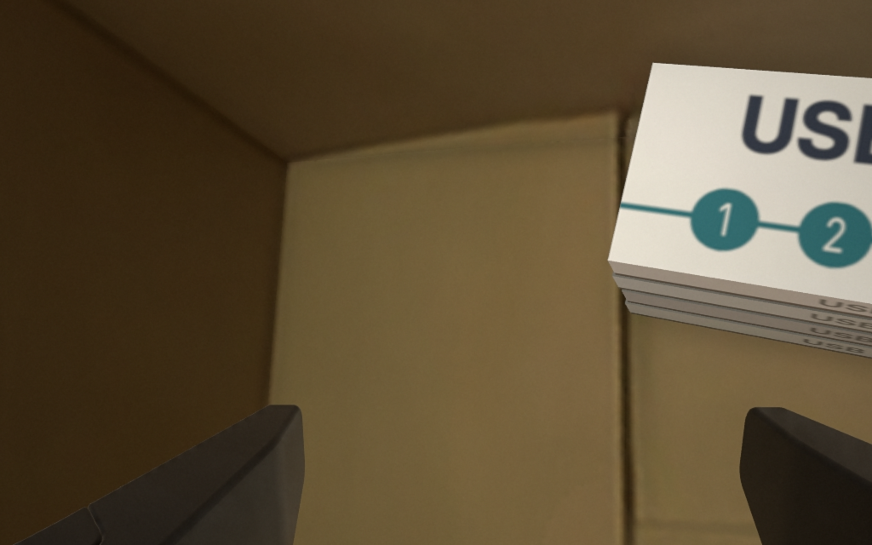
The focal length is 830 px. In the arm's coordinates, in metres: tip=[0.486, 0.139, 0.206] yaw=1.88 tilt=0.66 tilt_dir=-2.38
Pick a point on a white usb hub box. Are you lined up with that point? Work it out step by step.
White usb hub box: at (847, 346)
Going straight down, the gripper lands at: (666, 488)
Gap right in the image ≈ 0.064 m
Gap up in the image ≈ 0.046 m
Image right, in the arm's axes = (cos(yaw), sin(yaw)) = (cos(1.88), sin(1.88)) = (-0.304, 0.953)
Image up, in the arm's axes = (-sin(yaw), cos(yaw)) = (-0.953, -0.304)
Move = gap right × image right + gap up × image up = 0.064 × (-0.304, 0.953) + 0.046 × (-0.953, -0.304) = (-0.063, 0.047) m
New position = tip + move = (0.486, 0.139) + (-0.063, 0.047) = (0.423, 0.186) m
Length of the move = √((-0.063)² + 0.047²) = 0.079 m
Lined up (within 0.02 m)? 0.079 ≥ 0.02, so no
